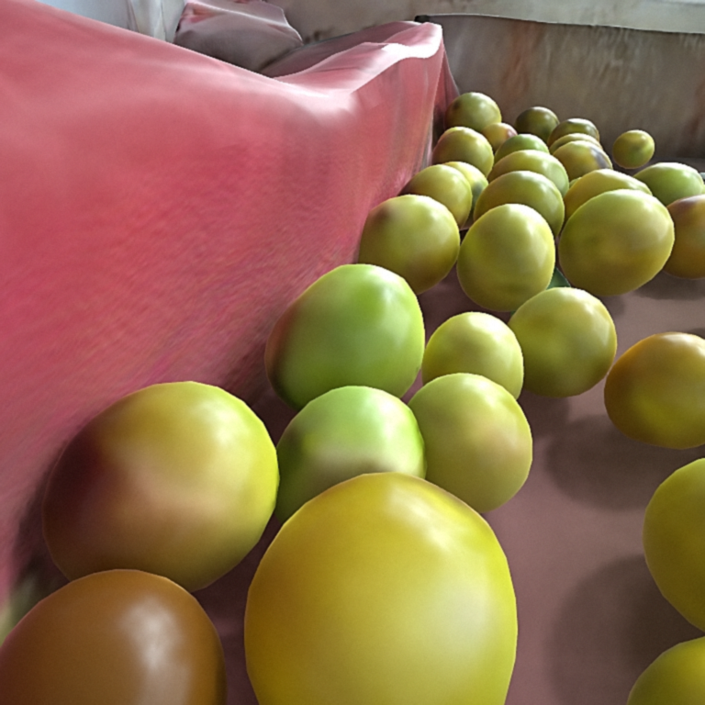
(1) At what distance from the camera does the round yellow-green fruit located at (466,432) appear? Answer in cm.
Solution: 12.8 centimetres
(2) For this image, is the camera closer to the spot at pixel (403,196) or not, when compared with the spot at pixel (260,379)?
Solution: no
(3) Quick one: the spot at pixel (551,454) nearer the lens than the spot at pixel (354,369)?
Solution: no
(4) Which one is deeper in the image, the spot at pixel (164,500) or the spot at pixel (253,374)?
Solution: the spot at pixel (253,374)
